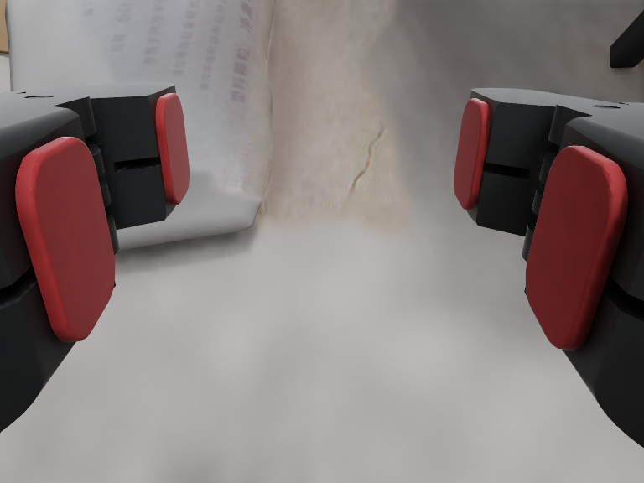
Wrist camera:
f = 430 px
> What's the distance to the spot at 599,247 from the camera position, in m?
It's 0.07m away.
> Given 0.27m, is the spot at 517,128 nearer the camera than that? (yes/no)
Yes.
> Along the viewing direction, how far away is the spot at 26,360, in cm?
7cm from the camera.
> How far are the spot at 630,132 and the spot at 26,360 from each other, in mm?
It's about 103mm.
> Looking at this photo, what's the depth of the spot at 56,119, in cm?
Looks like 8cm.
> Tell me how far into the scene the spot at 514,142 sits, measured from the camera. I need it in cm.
Around 12cm.
